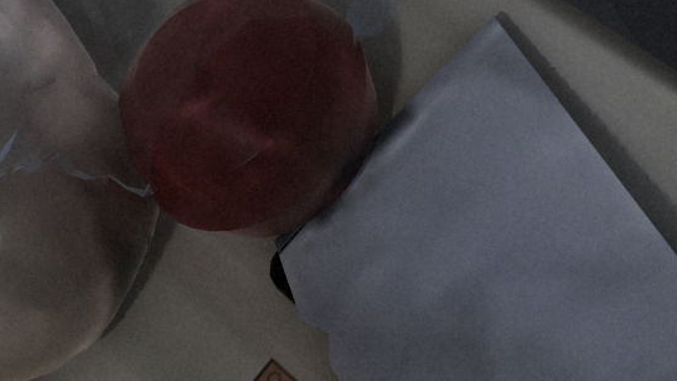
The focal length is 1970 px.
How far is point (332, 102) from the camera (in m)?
0.592
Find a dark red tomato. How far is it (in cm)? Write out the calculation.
Position in the image: (318, 127)
Edges: (194, 228), (343, 41)
Span in pixels = √((343 − 194)² + (228 − 41)²) = 239 px
Physical span ≈ 7.3 cm
Distance from the camera = focal length × physical span / span in pixels = 1970 × 7.3 / 239 = 60.2 cm
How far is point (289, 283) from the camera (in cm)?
60.8
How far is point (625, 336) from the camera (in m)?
0.537
